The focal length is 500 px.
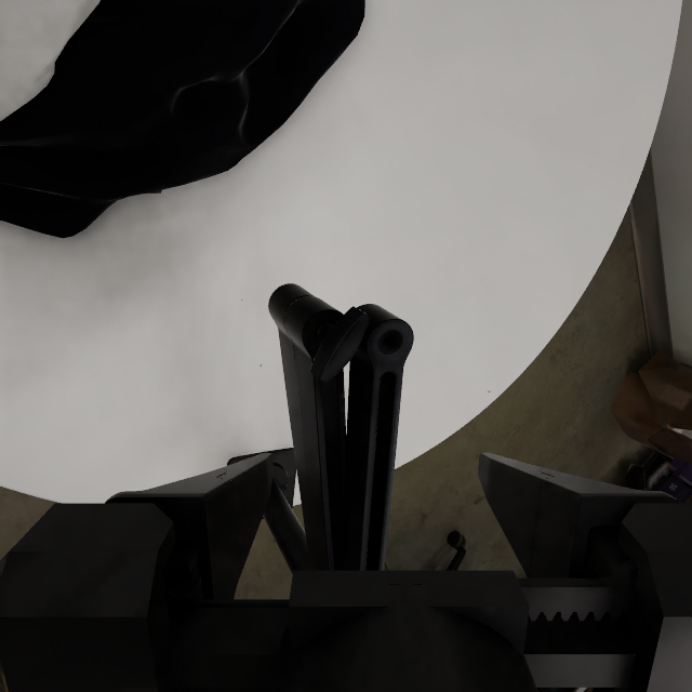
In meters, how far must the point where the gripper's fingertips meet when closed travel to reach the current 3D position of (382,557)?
0.111

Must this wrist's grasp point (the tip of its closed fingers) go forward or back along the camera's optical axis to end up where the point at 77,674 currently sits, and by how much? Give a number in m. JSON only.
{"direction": "back", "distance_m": 0.098}

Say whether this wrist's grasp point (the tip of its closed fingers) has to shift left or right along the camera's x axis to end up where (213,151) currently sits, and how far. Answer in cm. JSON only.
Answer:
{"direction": "left", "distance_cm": 10.8}

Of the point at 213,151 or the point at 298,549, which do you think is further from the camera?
the point at 298,549

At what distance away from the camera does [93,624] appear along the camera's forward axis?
0.346 feet

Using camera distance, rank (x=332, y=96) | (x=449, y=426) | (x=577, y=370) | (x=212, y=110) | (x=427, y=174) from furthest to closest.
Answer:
1. (x=577, y=370)
2. (x=449, y=426)
3. (x=427, y=174)
4. (x=332, y=96)
5. (x=212, y=110)

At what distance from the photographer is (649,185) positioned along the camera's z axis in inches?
64.09

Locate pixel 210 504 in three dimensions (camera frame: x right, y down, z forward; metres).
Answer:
(-0.037, 0.044, 0.137)

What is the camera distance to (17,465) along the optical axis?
1.357 feet

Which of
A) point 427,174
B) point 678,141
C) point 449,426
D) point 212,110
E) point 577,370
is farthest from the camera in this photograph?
point 577,370

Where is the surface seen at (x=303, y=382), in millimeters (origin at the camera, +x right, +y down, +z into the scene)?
(-23, 20, 270)

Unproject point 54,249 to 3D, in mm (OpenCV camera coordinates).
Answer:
(-217, -72, 370)

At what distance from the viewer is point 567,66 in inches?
20.64

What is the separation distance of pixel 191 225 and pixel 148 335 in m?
0.101

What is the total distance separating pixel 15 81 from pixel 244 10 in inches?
5.61

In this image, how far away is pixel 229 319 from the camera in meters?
0.453

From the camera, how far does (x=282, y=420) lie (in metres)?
0.520

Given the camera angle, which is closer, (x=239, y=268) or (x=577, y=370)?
(x=239, y=268)

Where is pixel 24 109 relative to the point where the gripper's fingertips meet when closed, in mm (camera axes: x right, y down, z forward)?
(-189, -178, 66)

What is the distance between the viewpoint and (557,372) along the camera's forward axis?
6.211ft

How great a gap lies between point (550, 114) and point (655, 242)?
1.502 m

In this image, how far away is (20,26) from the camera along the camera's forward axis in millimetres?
232

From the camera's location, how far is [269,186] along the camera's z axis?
1.399 ft

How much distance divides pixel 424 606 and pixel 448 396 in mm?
535

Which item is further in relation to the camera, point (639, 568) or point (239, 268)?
point (239, 268)

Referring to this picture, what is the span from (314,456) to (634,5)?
1.960 feet

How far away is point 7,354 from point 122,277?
4.04 inches
